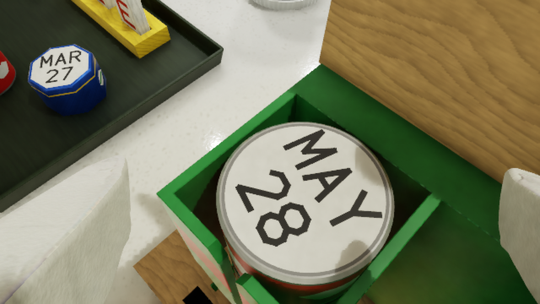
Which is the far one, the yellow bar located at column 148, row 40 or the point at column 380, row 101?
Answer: The yellow bar located at column 148, row 40.
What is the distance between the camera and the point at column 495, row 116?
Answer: Approximately 0.110 metres.
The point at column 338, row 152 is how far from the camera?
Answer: Approximately 0.123 metres.
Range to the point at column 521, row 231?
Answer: Approximately 0.064 metres.
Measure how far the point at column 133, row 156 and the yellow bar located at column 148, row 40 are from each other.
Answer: Approximately 0.126 metres.
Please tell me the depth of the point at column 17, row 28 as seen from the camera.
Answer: Approximately 0.419 metres.
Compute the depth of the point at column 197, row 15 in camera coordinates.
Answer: Approximately 0.434 metres.
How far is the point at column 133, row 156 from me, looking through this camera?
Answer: Approximately 0.335 metres.
